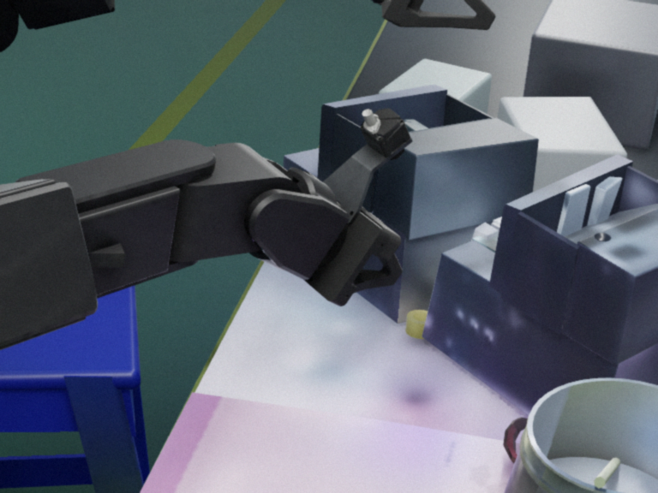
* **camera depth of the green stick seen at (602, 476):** 886 mm
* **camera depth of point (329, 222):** 1070 mm
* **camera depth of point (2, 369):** 1706 mm
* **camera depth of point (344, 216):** 1077 mm
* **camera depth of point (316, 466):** 1049 mm
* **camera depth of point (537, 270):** 1083 mm
